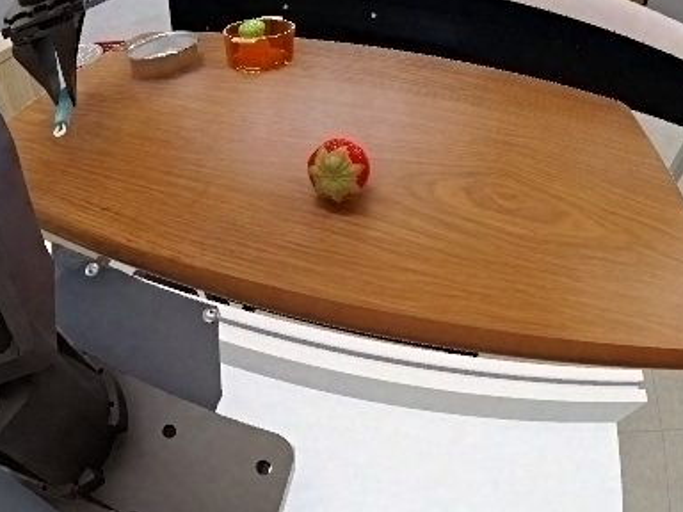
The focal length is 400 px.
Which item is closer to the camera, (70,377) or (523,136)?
(70,377)

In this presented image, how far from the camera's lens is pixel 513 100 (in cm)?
37.5

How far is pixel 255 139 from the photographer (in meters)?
0.308

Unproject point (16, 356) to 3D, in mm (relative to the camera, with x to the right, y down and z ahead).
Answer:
(-85, 29, 78)

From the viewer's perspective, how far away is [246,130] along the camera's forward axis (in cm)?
31.7

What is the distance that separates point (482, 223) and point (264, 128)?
0.638ft

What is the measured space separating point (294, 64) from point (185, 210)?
250 millimetres

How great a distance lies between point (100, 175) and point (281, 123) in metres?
0.161

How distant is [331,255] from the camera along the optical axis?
231mm

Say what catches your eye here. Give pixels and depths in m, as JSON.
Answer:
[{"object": "red toy strawberry", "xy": [333, 171], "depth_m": 0.234}, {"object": "silver pan", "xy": [168, 45], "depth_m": 0.436}, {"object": "orange transparent bowl", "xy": [274, 52], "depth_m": 0.384}]

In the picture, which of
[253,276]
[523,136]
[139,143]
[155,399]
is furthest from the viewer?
[523,136]

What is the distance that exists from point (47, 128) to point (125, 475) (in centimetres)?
36.9

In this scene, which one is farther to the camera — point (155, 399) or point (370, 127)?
point (370, 127)

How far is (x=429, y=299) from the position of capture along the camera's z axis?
8.29 inches

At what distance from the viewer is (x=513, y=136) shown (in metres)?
0.324

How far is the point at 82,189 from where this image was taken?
0.264 metres

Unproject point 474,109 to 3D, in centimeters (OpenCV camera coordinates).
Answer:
(13.0, -14.4, 35.4)

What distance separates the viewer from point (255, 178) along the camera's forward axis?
27.5cm
